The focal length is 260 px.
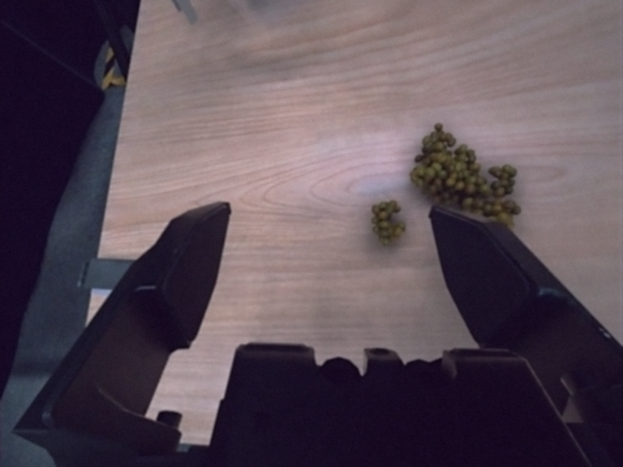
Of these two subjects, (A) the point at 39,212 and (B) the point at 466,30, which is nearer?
(B) the point at 466,30

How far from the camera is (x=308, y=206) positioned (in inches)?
5.96

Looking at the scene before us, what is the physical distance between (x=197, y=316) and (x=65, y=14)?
166.8 cm

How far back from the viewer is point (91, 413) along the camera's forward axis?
0.045 meters

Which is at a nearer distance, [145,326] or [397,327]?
[145,326]

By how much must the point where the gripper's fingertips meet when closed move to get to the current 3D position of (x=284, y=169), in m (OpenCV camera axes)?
(-0.026, -0.029, 0.051)

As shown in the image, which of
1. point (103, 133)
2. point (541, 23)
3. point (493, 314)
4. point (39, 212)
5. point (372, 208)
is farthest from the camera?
point (103, 133)

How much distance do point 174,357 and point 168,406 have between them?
0.080 ft

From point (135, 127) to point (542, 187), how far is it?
0.852ft

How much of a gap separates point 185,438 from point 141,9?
0.325 meters

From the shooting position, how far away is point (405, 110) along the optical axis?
15.4cm

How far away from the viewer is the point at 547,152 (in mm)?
133

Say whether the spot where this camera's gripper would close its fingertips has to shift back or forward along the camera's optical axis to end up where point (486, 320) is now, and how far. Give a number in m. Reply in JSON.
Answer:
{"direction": "back", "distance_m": 0.036}

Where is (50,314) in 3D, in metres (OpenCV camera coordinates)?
(-0.906, 0.280, 0.909)

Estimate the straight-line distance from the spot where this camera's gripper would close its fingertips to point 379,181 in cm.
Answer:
5.1

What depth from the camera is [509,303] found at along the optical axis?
6.5 cm

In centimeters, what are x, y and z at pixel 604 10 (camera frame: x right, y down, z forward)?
(16.2, -12.4, 14.5)

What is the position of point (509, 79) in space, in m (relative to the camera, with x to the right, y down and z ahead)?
(0.110, -0.086, 0.146)

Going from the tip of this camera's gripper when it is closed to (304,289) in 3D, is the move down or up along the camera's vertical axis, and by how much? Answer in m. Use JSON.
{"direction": "down", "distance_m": 0.041}

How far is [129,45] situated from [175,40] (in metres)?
1.401

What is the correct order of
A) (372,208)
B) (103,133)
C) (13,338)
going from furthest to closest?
(103,133), (13,338), (372,208)

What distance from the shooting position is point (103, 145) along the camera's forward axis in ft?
3.488

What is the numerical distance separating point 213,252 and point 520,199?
0.145 meters

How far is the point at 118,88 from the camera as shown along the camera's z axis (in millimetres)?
1130

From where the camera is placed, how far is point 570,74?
0.140 m

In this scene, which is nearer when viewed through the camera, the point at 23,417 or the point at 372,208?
the point at 23,417

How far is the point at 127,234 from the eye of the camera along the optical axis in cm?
17.2
